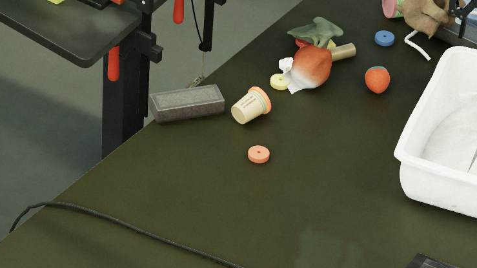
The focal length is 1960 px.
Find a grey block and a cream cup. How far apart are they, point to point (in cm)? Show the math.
Grey block: pixel (178, 103), depth ≈ 343.5 cm
Cream cup: pixel (252, 104), depth ≈ 344.1 cm
Offset across the image ≈ 13.0 cm
Depth offset = 344.1 - 343.5 = 0.6 cm
Distance = √(offset across the image² + depth offset²) = √(13.0² + 0.6²) = 13.0 cm
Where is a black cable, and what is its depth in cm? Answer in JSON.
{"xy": [237, 267], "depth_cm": 317.9}
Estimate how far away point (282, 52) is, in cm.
362.8
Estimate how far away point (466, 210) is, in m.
3.333
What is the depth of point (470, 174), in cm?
326.3
